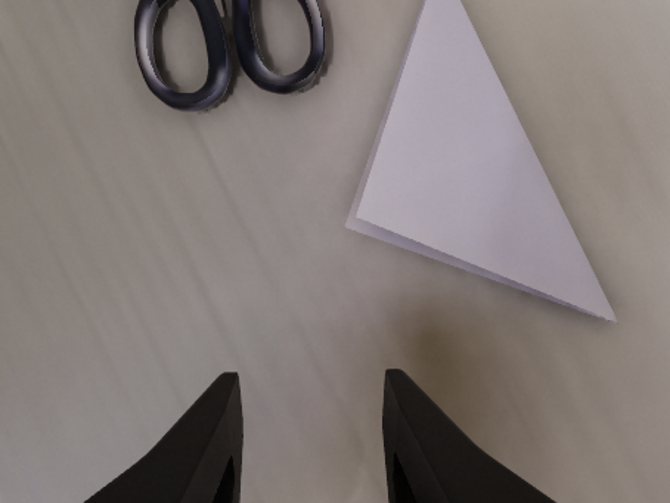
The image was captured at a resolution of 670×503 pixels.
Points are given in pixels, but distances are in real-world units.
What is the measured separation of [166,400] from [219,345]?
2.5 centimetres

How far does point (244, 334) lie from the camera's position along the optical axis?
21.4 cm

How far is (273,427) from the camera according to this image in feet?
0.697

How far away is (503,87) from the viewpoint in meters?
0.227

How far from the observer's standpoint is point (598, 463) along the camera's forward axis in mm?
219

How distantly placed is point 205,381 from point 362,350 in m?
0.054

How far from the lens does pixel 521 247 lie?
21.4 cm

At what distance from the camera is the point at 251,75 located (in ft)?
0.700

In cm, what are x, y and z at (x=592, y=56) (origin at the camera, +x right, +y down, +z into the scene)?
(9.1, -6.9, 23.0)

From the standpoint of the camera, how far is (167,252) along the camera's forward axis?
0.215 metres

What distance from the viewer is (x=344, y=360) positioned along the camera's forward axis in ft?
0.708

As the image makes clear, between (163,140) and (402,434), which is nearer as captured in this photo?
(402,434)

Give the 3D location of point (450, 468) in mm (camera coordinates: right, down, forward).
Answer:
(14, 26, 75)

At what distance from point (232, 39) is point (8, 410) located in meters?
0.147

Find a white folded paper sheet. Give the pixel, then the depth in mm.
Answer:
(452,151), 213 mm

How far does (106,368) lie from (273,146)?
94 mm

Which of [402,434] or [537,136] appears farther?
[537,136]
